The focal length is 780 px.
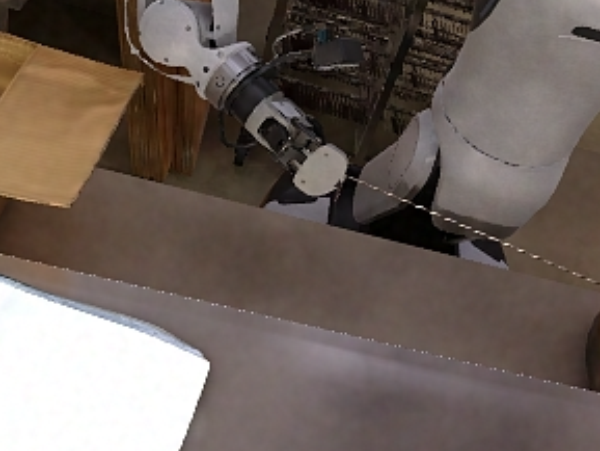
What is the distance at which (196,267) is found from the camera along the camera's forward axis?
1039 mm

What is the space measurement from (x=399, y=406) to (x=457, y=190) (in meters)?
0.466

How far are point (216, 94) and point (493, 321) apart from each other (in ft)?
1.731

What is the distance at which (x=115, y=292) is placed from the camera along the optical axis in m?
0.801

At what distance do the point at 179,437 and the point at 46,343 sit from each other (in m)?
0.147

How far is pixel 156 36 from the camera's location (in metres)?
0.836

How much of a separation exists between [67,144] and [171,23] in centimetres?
17.3

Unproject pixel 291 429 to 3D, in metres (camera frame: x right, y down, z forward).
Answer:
(-0.007, 0.187, 0.746)

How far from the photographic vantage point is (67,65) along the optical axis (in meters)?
0.942

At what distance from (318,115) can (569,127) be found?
5.289ft

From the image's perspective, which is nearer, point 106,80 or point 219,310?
point 219,310

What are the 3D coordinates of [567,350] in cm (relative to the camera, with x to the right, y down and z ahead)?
(37.8, 17.4, 110.3)

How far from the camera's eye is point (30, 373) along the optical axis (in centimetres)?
69.7

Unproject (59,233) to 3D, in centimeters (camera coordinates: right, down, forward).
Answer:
(-31.0, 0.8, 102.1)

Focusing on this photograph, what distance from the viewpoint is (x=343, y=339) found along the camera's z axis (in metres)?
0.831

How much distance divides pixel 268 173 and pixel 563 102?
4.647 feet

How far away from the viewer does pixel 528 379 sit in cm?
85.6

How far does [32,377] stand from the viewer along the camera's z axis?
695mm

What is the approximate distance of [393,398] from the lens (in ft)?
2.615
